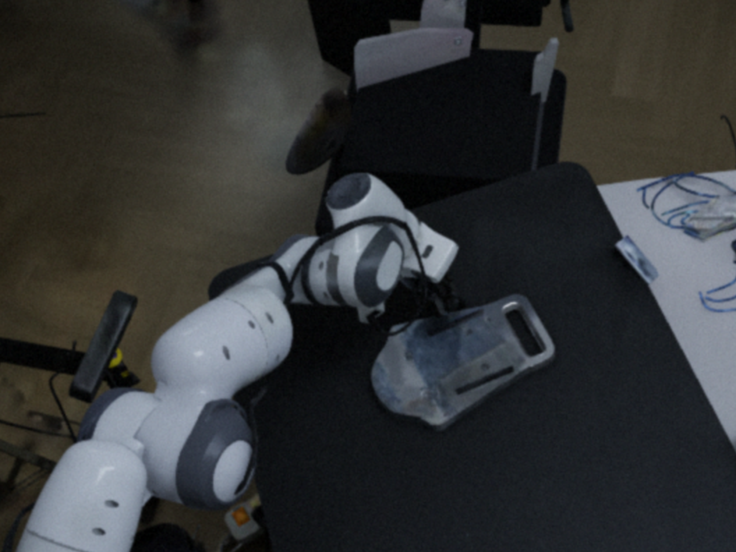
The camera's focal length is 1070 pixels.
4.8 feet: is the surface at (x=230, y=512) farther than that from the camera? Yes
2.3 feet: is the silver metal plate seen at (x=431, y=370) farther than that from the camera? Yes
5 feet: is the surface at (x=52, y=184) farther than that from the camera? Yes
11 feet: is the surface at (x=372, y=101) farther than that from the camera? No
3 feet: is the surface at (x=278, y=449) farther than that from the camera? Yes
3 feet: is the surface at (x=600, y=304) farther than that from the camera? Yes
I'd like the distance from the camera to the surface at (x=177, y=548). 5 feet
